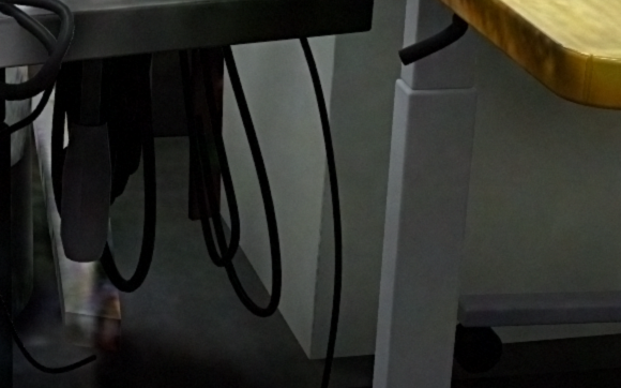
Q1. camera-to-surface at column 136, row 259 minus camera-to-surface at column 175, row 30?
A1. About 167 centimeters.

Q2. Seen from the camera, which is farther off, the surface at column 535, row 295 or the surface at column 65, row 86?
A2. The farther one is the surface at column 535, row 295.

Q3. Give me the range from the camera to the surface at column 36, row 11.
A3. The depth is 66 centimeters.

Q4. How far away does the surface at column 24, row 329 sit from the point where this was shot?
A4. 214 centimeters from the camera.

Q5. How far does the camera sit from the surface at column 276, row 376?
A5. Maybe 206 centimeters.

